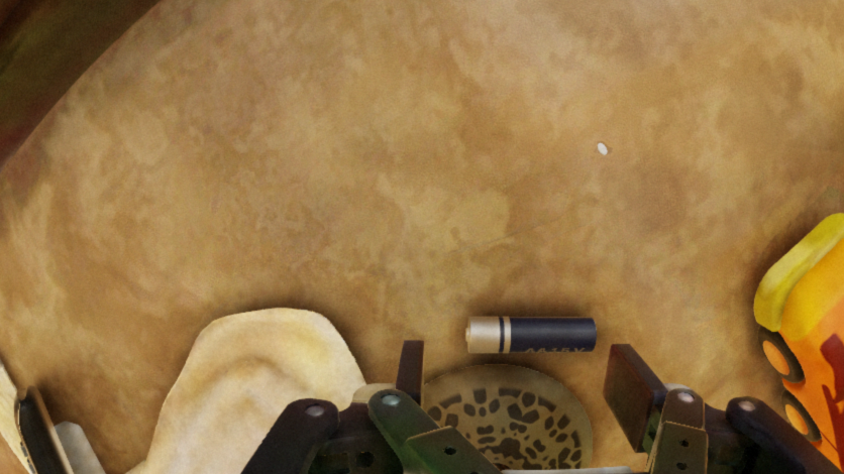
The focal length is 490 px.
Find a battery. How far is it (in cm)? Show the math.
Pixel: (510, 333)
Opposite edges: (465, 334), (596, 334)
Apparent size = 596 - 465 = 131 px
Physical size ≈ 5.0 cm
Depth = focal length × physical size / apparent size = 490 × 5.0 / 131 = 18.7 cm
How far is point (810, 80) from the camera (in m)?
0.157
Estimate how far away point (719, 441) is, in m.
0.114
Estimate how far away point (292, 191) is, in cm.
17.6
